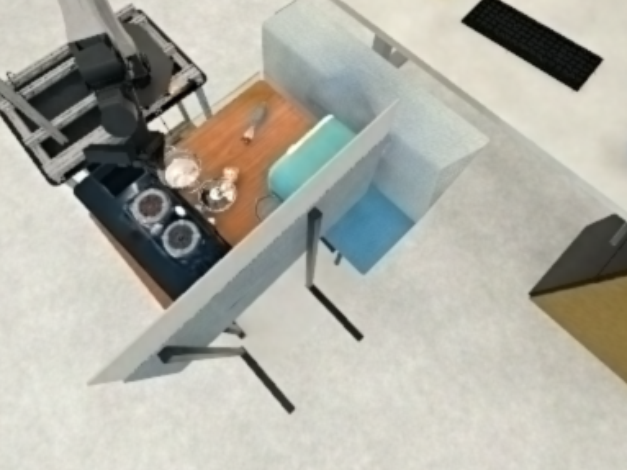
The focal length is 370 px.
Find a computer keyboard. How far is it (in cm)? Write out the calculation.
Pixel: (567, 63)
Endpoints: (474, 6), (590, 75)
Span in pixels = sqrt((590 - 474)^2 + (75 - 6)^2) = 135 px
True span: about 35.6 cm
Distance = focal length * true span / span in pixels = 370 * 35.6 / 135 = 97.6 cm
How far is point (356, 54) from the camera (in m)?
0.943
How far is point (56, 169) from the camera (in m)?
0.917
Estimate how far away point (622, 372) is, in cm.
136.6
